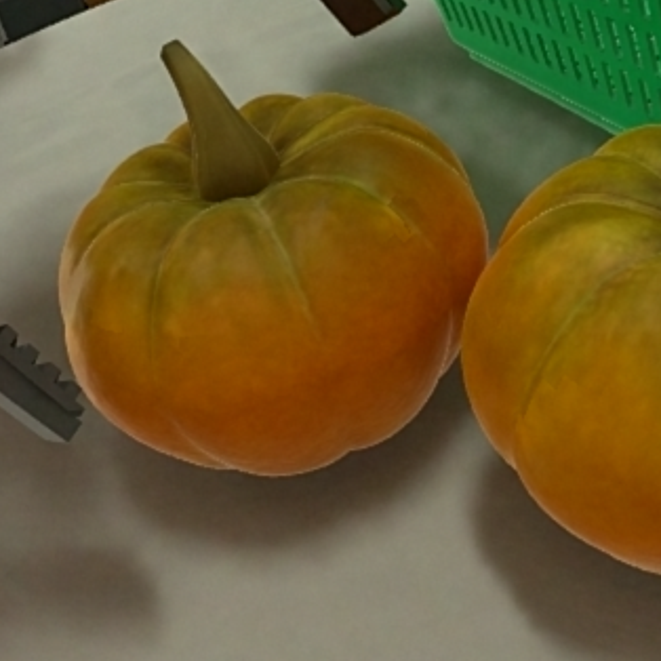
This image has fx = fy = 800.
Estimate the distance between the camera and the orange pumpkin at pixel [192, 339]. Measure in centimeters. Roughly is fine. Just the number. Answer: 11
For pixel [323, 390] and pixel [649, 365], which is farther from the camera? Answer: pixel [323, 390]
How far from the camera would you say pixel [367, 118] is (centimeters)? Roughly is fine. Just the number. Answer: 14
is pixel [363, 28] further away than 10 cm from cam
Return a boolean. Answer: True
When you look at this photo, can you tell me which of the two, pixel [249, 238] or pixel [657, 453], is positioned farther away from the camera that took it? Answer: pixel [249, 238]
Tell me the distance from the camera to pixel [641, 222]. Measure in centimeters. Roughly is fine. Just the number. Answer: 10
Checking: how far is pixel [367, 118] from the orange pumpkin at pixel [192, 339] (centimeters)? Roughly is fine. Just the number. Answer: 5
